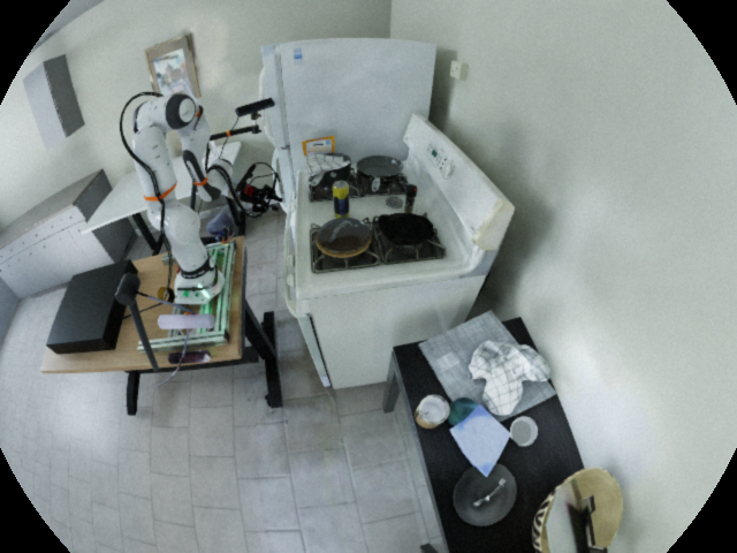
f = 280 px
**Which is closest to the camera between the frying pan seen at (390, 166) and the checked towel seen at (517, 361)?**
The checked towel

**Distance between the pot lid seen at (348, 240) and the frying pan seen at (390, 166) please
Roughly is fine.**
~56 centimetres

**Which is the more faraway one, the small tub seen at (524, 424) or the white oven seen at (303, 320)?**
The white oven

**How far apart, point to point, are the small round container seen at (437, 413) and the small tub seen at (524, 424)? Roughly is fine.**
~29 centimetres

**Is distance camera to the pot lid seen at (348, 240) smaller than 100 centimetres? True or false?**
True

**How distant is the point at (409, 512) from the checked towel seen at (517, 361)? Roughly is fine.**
~99 centimetres

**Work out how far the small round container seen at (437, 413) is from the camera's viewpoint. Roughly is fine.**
~72 centimetres

